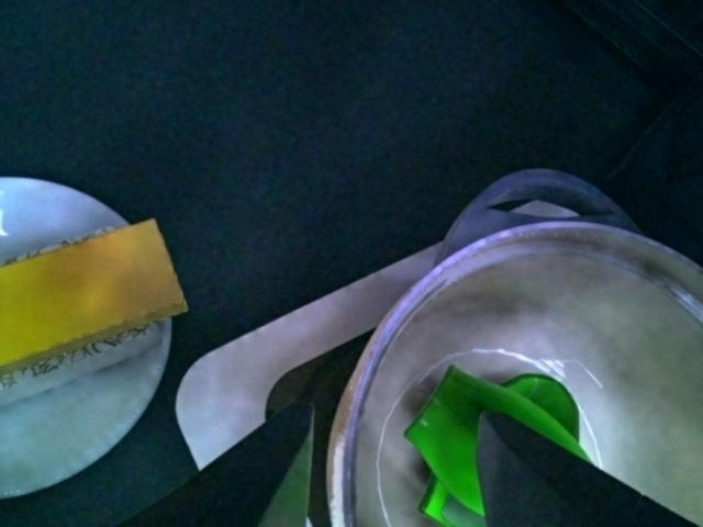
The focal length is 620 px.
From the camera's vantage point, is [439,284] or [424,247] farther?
[424,247]

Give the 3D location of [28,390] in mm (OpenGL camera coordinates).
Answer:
(-94, -37, -180)

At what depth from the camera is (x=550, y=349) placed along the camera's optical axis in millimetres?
196

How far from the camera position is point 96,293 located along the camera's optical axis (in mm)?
166

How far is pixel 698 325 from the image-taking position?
158 mm

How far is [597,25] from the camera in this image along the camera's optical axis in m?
0.286

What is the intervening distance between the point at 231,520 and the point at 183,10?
0.760 feet

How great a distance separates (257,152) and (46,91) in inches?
3.12

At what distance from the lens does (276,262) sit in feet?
0.744

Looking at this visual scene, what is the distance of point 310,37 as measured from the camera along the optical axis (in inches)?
10.15

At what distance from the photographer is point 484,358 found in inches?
7.58

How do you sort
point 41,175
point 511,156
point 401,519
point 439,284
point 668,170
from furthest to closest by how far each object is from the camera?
point 511,156 → point 668,170 → point 41,175 → point 401,519 → point 439,284

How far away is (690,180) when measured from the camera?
225 mm

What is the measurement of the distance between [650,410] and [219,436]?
12.9cm

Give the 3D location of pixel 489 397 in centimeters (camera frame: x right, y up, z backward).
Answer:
(3.7, -3.6, -16.6)

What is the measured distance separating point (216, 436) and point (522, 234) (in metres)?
0.099

